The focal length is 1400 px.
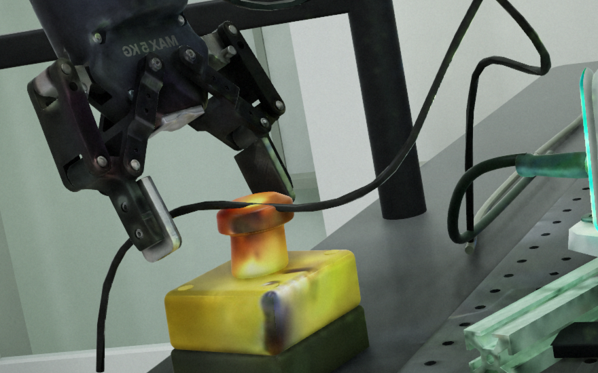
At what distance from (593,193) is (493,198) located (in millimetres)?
316

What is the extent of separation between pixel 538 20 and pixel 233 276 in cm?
179.5

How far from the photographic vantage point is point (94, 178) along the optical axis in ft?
2.118

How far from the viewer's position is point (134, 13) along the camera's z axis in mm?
679

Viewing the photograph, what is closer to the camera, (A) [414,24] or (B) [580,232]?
(B) [580,232]

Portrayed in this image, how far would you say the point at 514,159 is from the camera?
0.705 metres

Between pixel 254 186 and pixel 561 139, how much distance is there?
469mm

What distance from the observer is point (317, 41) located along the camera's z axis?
2.263m

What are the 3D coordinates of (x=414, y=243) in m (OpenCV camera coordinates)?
(0.075, 0.037, 0.905)

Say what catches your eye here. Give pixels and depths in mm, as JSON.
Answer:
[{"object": "stop button", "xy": [220, 334], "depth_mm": 680}]

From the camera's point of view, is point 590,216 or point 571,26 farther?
point 571,26

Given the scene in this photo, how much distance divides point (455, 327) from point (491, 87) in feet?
5.941

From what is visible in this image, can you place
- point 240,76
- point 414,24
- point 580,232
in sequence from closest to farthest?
point 580,232, point 240,76, point 414,24

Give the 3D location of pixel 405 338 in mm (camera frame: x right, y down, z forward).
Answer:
(55, 79, 725)

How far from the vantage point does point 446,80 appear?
249.4cm

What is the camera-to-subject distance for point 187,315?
0.691 meters

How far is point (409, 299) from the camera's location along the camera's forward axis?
2.593ft

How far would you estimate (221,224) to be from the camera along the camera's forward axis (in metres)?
0.692
